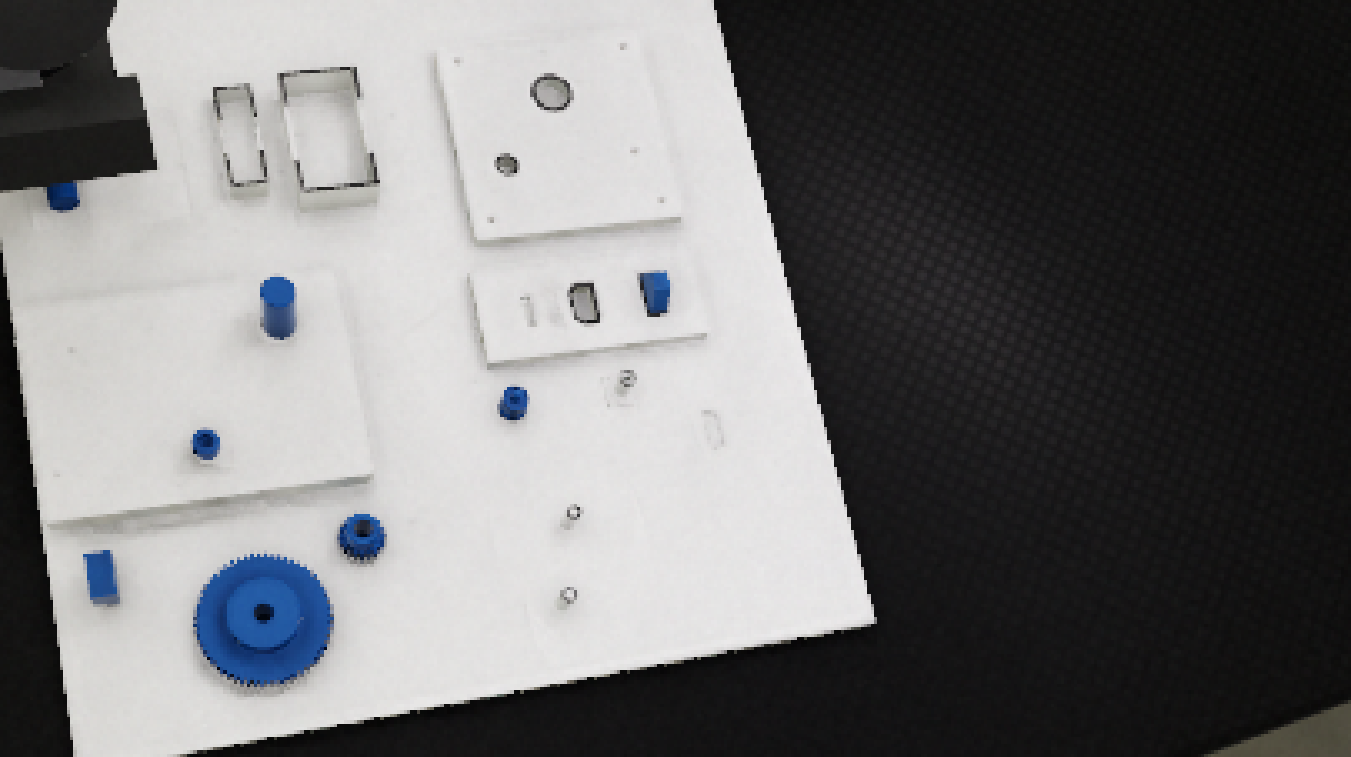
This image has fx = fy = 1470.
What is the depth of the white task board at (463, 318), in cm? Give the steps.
Real span: about 38.3 cm
Edge pixels: (23, 402), (780, 259)
Span in pixels = sqrt((780 - 23)^2 + (402 - 259)^2) = 770 px
Distance = focal length * real span / span in pixels = 1470 * 38.3 / 770 = 73.1 cm
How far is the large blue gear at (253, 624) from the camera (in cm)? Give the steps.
Real span: about 6.0 cm
Edge pixels: (203, 650), (324, 590)
Span in pixels = sqrt((324 - 203)^2 + (650 - 590)^2) = 135 px
Distance = focal length * real span / span in pixels = 1470 * 6.0 / 135 = 65.3 cm
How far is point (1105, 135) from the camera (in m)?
0.840
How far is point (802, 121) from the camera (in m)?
0.806
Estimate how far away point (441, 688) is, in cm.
68.7
